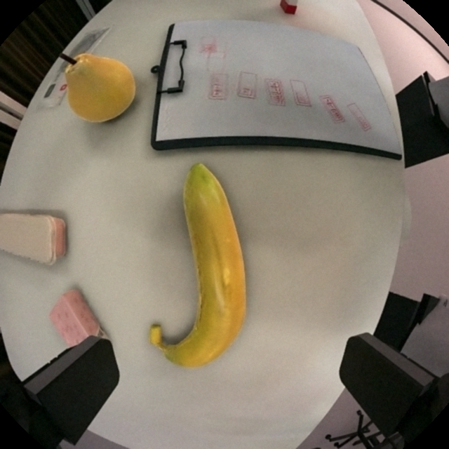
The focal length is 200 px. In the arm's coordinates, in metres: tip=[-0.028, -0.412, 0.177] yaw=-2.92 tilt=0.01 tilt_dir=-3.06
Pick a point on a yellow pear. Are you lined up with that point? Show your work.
Yellow pear: at (89, 78)
Where the gripper would land: (226, 296)
Gap right in the image ~ -0.113 m
Gap up in the image ~ 0.172 m
Image right, in the arm's axes = (cos(yaw), sin(yaw)) = (cos(-2.92), sin(-2.92)) = (-0.976, -0.220)
Image up, in the arm's axes = (-sin(yaw), cos(yaw)) = (0.220, -0.976)
Move = gap right * image right + gap up * image up = -0.113 * (-0.976, -0.220) + 0.172 * (0.220, -0.976) = (0.148, -0.143) m
New position = tip + move = (-0.028, -0.412) + (0.148, -0.143) = (0.120, -0.555) m
Distance to move = sqrt(0.148**2 + (-0.143)**2) = 0.206 m
Lined up (within 0.02 m)? 0.206 >= 0.02, so no
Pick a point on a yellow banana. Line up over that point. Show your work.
Yellow banana: at (218, 273)
Where the gripper would land: (226, 296)
Gap right in the image ~ -0.005 m
Gap up in the image ~ 0.017 m
Image right, in the arm's axes = (cos(yaw), sin(yaw)) = (cos(-2.92), sin(-2.92)) = (-0.976, -0.220)
Image up, in the arm's axes = (-sin(yaw), cos(yaw)) = (0.220, -0.976)
Move = gap right * image right + gap up * image up = -0.005 * (-0.976, -0.220) + 0.017 * (0.220, -0.976) = (0.009, -0.015) m
New position = tip + move = (-0.028, -0.412) + (0.009, -0.015) = (-0.019, -0.427) m
Distance to move = sqrt(0.009**2 + (-0.015)**2) = 0.017 m
Lined up already (within 0.02 m)? 0.017 < 0.02, so yes
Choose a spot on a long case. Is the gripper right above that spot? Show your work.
Long case: at (59, 243)
Where the gripper would land: (226, 296)
Gap right in the image ~ -0.175 m
Gap up in the image ~ 0.031 m
Image right, in the arm's axes = (cos(yaw), sin(yaw)) = (cos(-2.92), sin(-2.92)) = (-0.976, -0.220)
Image up, in the arm's axes = (-sin(yaw), cos(yaw)) = (0.220, -0.976)
Move = gap right * image right + gap up * image up = -0.175 * (-0.976, -0.220) + 0.031 * (0.220, -0.976) = (0.178, 0.008) m
New position = tip + move = (-0.028, -0.412) + (0.178, 0.008) = (0.150, -0.404) m
Distance to move = sqrt(0.178**2 + 0.008**2) = 0.178 m
Lined up (within 0.02 m)? 0.178 >= 0.02, so no
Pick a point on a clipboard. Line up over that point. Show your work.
Clipboard: at (273, 95)
Where the gripper would land: (226, 296)
Gap right in the image ~ 0.051 m
Gap up in the image ~ 0.187 m
Image right, in the arm's axes = (cos(yaw), sin(yaw)) = (cos(-2.92), sin(-2.92)) = (-0.976, -0.220)
Image up, in the arm's axes = (-sin(yaw), cos(yaw)) = (0.220, -0.976)
Move = gap right * image right + gap up * image up = 0.051 * (-0.976, -0.220) + 0.187 * (0.220, -0.976) = (-0.009, -0.194) m
New position = tip + move = (-0.028, -0.412) + (-0.009, -0.194) = (-0.037, -0.606) m
Distance to move = sqrt((-0.009)**2 + (-0.194)**2) = 0.194 m
Lined up already (within 0.02 m)? 0.194 >= 0.02, so no
